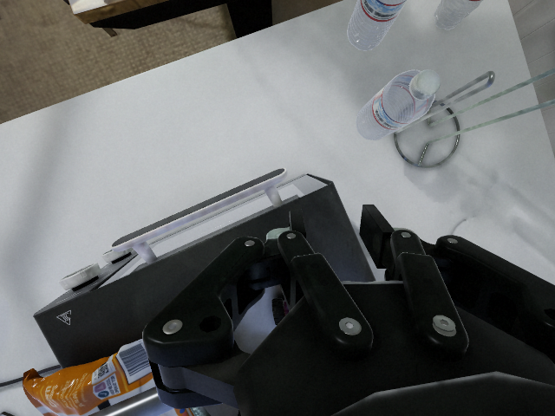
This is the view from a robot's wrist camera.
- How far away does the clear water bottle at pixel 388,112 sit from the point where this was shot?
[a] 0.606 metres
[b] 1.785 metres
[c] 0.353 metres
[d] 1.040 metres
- c
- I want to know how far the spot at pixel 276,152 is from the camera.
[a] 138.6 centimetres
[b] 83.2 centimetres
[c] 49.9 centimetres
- c
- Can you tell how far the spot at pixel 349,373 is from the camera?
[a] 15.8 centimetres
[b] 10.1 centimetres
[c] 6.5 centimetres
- c
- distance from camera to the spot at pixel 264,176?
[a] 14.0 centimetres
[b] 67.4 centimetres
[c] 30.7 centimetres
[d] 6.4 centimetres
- c
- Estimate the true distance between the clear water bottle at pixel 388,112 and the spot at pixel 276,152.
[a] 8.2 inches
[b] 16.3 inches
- a
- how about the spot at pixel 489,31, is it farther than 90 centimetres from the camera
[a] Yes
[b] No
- b
